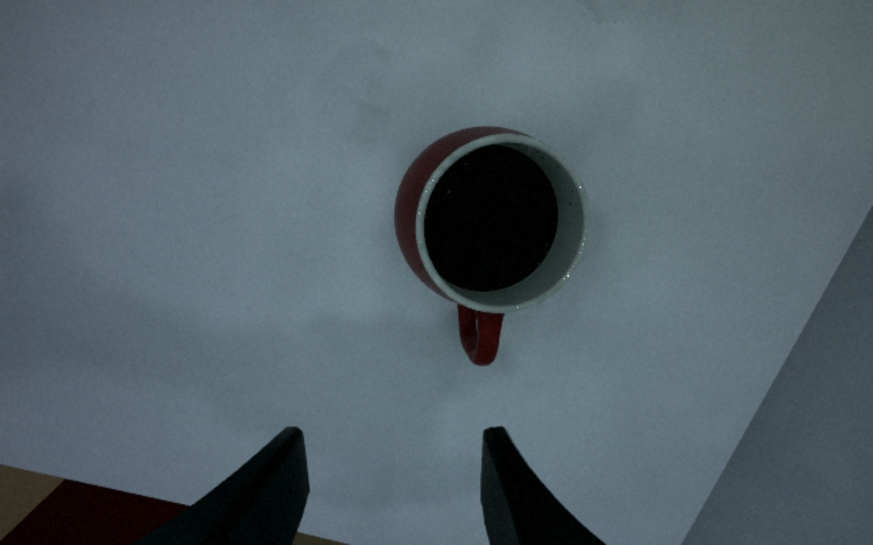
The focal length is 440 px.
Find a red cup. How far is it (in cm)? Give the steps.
Location: (490, 230)
Edge pixels: (412, 162), (555, 293)
Size in pixels = √((555 - 412)² + (293 - 162)²) = 194 px
Actual size ≈ 8.7 cm
Distance from the camera = focal length × actual size / size in pixels = 440 × 8.7 / 194 = 19.7 cm
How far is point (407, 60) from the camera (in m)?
0.248
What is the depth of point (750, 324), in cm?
31.3
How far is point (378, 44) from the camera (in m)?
0.244
